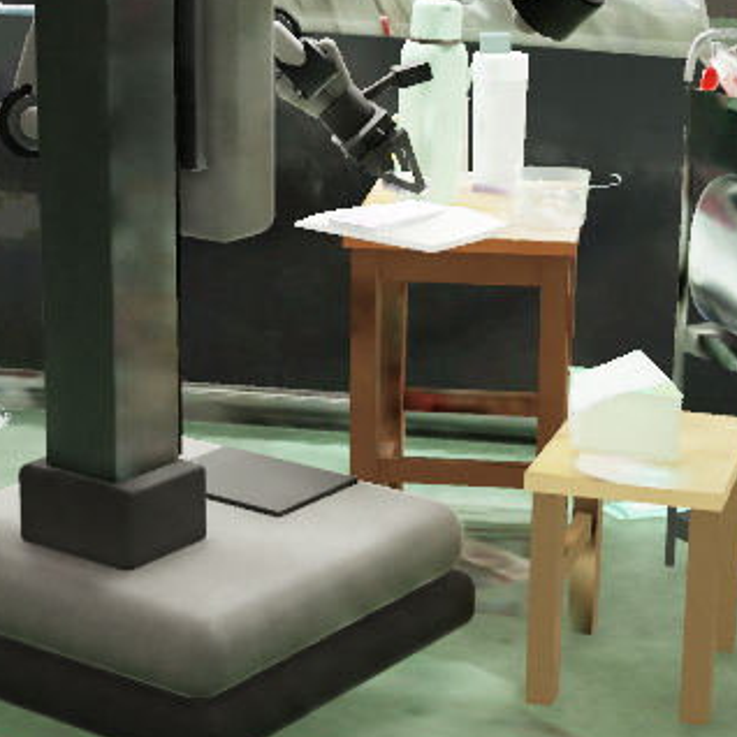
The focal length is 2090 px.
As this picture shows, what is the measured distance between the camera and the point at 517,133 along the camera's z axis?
267.7 cm

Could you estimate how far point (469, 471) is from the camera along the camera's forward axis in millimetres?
2546

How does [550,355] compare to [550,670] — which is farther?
[550,355]

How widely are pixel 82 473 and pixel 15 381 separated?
114.1 cm

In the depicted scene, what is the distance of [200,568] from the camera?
2158 millimetres

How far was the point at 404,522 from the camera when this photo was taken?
230.2 centimetres

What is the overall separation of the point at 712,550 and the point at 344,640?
0.401 metres

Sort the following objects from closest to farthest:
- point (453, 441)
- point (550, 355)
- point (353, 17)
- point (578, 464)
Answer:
point (578, 464) → point (550, 355) → point (353, 17) → point (453, 441)

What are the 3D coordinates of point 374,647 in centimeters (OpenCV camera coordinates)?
(0.6, 29.7, 223.7)

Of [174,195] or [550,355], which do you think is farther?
[550,355]

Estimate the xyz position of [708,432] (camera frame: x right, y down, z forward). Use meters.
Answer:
(0.388, 0.073, 2.381)

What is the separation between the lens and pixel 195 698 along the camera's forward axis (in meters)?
2.059

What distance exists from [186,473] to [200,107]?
1.253ft

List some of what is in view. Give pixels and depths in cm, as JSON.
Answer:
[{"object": "black floor rail", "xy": [19, 385], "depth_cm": 328.0}, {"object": "low wooden stool", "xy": [710, 619], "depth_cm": 223.8}, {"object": "white notebook", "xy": [429, 239], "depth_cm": 238.2}, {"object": "tissue pack", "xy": [626, 385], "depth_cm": 223.1}, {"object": "clear plastic container", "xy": [566, 188], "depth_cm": 248.1}]

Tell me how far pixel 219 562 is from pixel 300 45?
1.963 feet

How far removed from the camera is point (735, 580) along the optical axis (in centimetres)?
243.5

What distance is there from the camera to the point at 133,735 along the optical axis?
2.080m

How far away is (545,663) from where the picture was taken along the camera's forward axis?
90.81 inches
